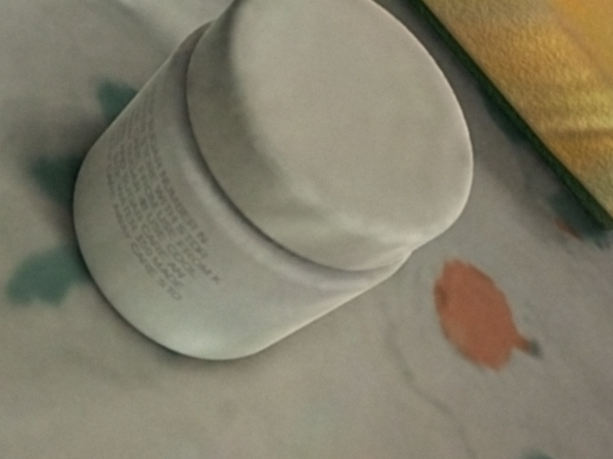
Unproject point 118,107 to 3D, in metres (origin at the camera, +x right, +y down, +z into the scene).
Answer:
(-0.037, -0.024, 0.170)

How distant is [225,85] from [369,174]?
0.078 feet

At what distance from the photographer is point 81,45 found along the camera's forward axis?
171 millimetres

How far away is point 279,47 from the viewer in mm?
127

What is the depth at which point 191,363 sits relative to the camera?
6.14 inches

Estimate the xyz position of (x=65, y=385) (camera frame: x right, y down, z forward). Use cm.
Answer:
(-3.8, 2.5, 14.0)

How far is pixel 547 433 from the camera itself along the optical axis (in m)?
0.205

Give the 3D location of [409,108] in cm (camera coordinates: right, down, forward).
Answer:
(1.6, -1.9, 14.0)

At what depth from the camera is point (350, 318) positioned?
18.4cm

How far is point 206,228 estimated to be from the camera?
12.8 cm

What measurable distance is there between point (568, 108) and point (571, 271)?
1.63 inches

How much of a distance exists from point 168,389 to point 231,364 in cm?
1.4

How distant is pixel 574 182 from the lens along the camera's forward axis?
250 mm

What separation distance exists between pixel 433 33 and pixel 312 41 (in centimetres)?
12.4

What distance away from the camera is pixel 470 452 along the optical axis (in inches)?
7.40

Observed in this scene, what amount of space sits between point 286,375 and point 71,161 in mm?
56

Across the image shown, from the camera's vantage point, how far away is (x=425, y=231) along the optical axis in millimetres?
129

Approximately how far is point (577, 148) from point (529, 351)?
5.9cm
